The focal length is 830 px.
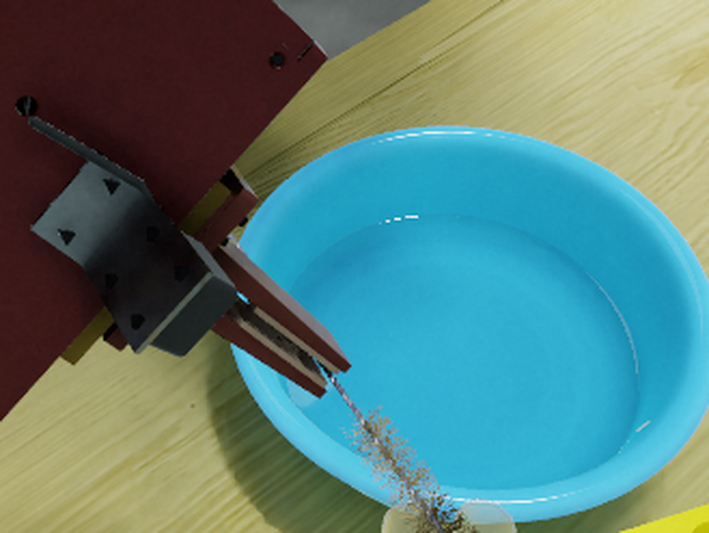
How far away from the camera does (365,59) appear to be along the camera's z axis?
757 mm

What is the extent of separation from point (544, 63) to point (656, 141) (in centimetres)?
11.9

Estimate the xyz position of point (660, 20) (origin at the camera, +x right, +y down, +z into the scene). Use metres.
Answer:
(0.262, -0.219, 0.784)

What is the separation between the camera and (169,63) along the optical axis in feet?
0.660

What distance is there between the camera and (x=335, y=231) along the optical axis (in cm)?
59.6

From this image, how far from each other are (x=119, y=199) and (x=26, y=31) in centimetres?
4.8

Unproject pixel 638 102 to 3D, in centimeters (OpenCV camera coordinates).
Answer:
(22.3, -13.4, 72.0)

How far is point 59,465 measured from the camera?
1.689ft

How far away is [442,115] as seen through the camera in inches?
28.01

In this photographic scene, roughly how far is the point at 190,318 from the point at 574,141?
54.5cm

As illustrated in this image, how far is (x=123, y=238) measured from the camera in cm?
20.9

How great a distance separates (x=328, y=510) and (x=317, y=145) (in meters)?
0.306

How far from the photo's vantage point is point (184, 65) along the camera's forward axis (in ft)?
0.665

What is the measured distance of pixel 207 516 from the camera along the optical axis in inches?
19.66

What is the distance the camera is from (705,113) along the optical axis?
711 mm

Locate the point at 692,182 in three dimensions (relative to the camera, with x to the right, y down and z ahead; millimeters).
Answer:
(242, -64, 666)

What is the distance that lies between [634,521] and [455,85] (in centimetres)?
37.9

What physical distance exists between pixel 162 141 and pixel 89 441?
369 millimetres
